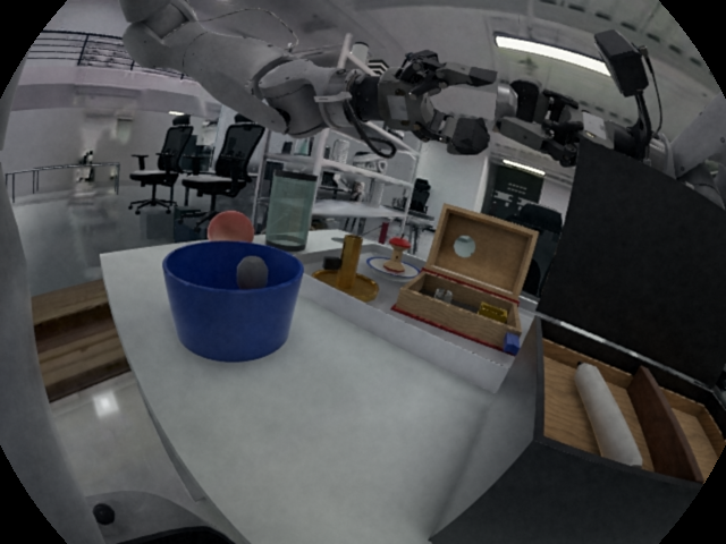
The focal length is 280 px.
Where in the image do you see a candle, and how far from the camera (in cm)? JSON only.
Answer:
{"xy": [605, 418], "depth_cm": 8.1}

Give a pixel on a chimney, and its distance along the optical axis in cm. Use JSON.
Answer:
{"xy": [295, 193], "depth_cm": 45.8}

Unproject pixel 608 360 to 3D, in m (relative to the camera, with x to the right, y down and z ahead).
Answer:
(0.173, 0.063, 0.133)

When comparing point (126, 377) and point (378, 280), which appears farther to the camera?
point (126, 377)

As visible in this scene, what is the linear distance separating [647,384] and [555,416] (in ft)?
0.28

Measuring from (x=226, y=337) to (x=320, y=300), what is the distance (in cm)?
14.6

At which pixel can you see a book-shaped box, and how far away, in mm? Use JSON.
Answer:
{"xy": [433, 302], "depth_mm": 316}

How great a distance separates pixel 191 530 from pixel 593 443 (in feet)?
1.99

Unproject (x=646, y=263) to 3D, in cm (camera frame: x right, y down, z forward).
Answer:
(19.3, -0.6, 11.8)

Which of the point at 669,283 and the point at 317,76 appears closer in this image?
the point at 669,283

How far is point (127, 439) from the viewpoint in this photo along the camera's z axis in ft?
1.97

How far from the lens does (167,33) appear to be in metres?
0.24

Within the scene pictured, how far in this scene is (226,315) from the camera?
6.82 inches

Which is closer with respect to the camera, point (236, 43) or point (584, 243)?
point (584, 243)

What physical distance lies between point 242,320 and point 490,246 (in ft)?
1.27

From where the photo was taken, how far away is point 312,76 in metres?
0.27

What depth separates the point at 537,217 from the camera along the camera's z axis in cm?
176.1

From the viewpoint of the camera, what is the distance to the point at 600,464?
48 mm

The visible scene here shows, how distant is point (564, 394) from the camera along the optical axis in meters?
0.12

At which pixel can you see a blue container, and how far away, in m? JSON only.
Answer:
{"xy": [246, 331], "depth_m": 0.187}

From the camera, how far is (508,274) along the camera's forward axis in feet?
1.34
